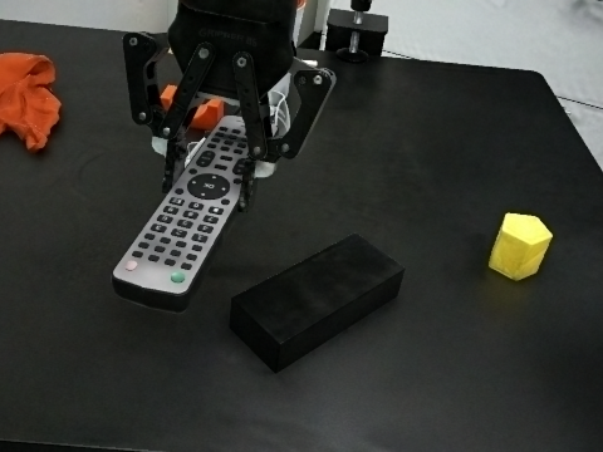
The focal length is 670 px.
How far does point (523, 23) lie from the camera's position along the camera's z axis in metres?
1.859

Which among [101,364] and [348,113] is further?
[348,113]

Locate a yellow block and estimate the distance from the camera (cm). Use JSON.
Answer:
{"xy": [511, 258], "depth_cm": 54.8}

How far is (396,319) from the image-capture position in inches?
19.92

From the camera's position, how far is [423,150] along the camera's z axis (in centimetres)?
70.4

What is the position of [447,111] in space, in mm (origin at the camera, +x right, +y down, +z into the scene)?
(167, -131, 777)

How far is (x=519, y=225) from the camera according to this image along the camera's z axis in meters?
0.549

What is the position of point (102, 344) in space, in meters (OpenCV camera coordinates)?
(-0.136, 0.081, 0.455)

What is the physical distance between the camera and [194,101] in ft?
1.435

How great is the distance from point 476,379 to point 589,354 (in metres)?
0.096

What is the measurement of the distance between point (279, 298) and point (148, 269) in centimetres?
10.8

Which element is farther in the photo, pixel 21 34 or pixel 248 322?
pixel 21 34

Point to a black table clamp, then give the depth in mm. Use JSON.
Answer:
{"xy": [358, 29], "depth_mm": 824}

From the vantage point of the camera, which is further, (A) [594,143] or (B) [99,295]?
(A) [594,143]

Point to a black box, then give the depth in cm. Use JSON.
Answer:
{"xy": [325, 286], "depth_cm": 48.0}

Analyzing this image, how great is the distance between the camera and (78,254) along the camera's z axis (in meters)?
0.522

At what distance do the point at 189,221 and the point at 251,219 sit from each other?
6.18 inches

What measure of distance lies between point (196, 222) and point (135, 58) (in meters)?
0.114

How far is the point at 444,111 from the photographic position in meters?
0.776

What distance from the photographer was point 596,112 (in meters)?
1.923
